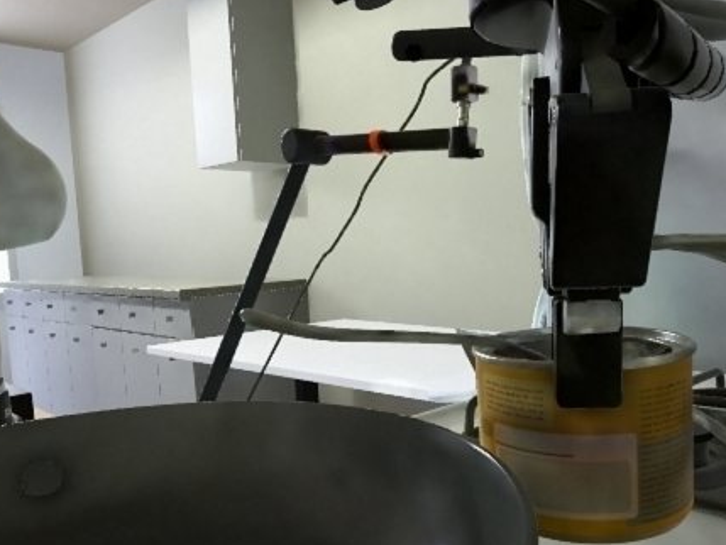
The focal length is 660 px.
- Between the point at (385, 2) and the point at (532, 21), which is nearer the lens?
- The point at (532, 21).
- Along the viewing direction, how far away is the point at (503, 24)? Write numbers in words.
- Two hundred thirteen millimetres.
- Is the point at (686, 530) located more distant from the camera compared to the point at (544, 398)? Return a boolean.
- True
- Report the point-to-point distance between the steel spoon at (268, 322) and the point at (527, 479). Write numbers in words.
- One hundred eight millimetres.
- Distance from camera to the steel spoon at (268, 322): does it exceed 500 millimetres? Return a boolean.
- False
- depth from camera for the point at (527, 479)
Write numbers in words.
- Two hundred thirty millimetres.
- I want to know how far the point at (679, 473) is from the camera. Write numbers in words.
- Two hundred twenty-five millimetres.
